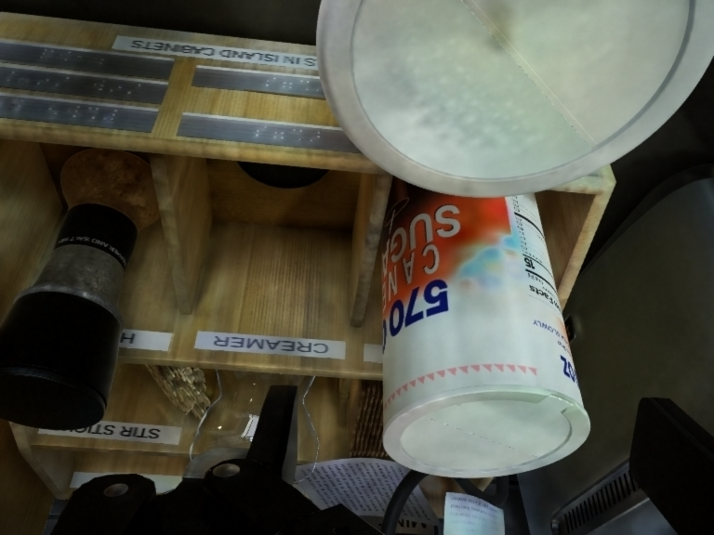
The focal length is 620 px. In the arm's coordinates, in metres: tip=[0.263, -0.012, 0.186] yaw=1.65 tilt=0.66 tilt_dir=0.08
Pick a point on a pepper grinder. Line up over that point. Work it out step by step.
Pepper grinder: pixel (62, 327)
Spot straight below the gripper: (420, 8)
Gap right in the image: about -0.159 m
Gap up in the image: about -0.090 m
Image right, in the arm's axes = (cos(yaw), sin(yaw)) = (cos(1.65), sin(1.65)) = (-0.079, 0.997)
Image up, in the arm's axes = (-sin(yaw), cos(yaw)) = (-0.997, -0.079)
Move = gap right * image right + gap up * image up = -0.159 * (-0.079, 0.997) + (-0.090) * (-0.997, -0.079) = (0.102, -0.151) m
New position = tip + move = (0.263, -0.012) + (0.102, -0.151) = (0.365, -0.163) m
Distance to move = sqrt(0.102^2 + (-0.151)^2) = 0.182 m
Already lined up (within 0.02 m)? 0.182 >= 0.02, so no
